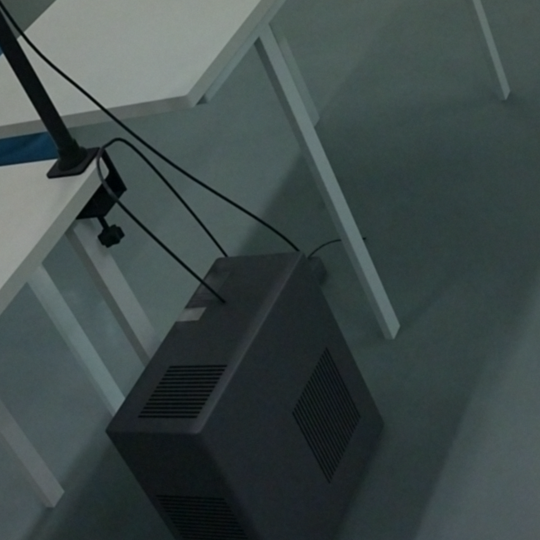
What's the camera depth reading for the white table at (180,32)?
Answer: 7.0 feet.
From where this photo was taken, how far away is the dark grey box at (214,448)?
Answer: 5.9 feet.
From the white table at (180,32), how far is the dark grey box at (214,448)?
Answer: 2.4 feet.
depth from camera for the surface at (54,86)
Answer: 7.1 feet.
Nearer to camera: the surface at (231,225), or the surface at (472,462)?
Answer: The surface at (472,462).
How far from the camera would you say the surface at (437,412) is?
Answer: 7.4 feet.
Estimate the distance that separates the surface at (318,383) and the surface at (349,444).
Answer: 0.5 feet.
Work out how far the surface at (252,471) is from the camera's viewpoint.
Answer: 6.2 feet.
